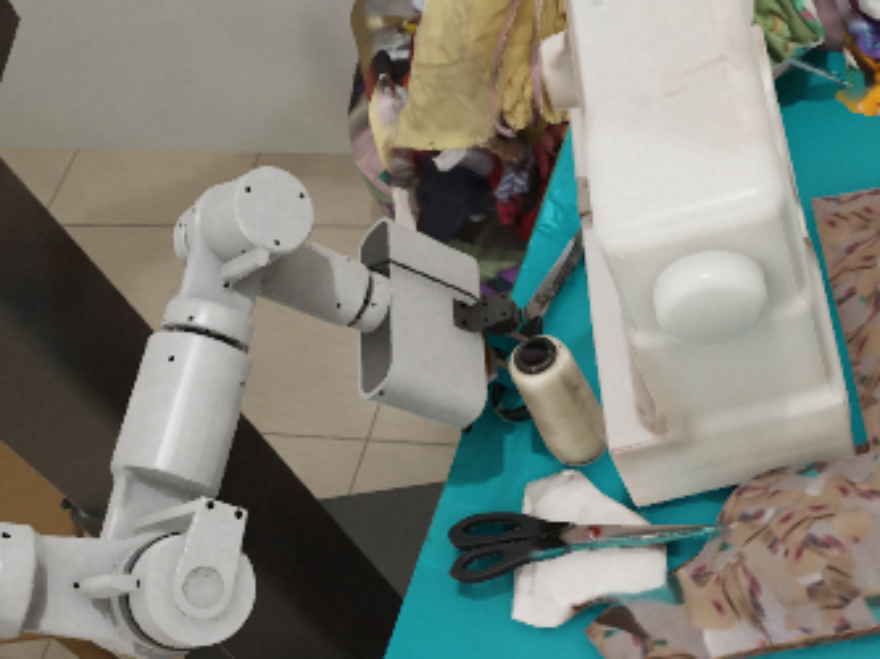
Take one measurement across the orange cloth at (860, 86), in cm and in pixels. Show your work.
Physical span ~ 4.6 cm
Endpoints: (847, 107), (875, 63)
Span in the image = sqrt((875 - 847)**2 + (107 - 63)**2) = 52 px
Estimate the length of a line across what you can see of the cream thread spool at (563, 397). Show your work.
Physical span ~ 5.1 cm
Endpoints: (532, 414), (589, 384)
Span in the image = sqrt((589 - 532)**2 + (414 - 384)**2) = 64 px
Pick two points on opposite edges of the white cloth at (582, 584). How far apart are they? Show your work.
Physical span ~ 12.5 cm
Endpoints: (513, 602), (666, 564)
Span in the image = sqrt((666 - 513)**2 + (602 - 564)**2) = 158 px
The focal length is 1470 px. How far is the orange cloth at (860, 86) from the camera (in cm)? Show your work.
Depth = focal length * physical span / span in the image = 1470 * 4.6 / 52 = 130.0 cm
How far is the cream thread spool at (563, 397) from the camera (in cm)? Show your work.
Depth = focal length * physical span / span in the image = 1470 * 5.1 / 64 = 117.1 cm
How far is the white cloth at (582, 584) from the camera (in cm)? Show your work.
Depth = focal length * physical span / span in the image = 1470 * 12.5 / 158 = 116.3 cm
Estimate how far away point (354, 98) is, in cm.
246.3
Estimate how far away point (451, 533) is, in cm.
118.1
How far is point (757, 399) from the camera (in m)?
1.058
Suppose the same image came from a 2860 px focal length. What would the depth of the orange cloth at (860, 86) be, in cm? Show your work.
Depth = focal length * physical span / span in the image = 2860 * 4.6 / 52 = 253.0 cm
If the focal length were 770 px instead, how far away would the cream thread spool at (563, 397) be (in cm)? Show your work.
Depth = focal length * physical span / span in the image = 770 * 5.1 / 64 = 61.4 cm
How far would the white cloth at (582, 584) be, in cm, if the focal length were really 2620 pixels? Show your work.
Depth = focal length * physical span / span in the image = 2620 * 12.5 / 158 = 207.3 cm
